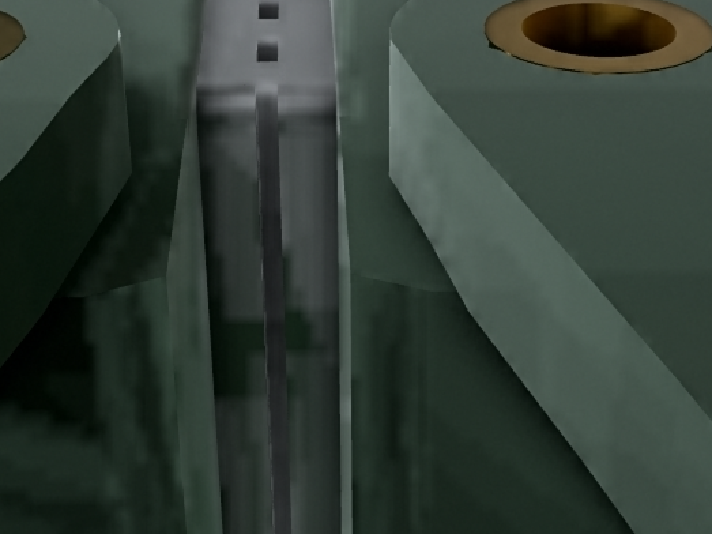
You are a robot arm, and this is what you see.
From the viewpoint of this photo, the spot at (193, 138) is two inches away.
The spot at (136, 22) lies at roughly two inches from the camera.
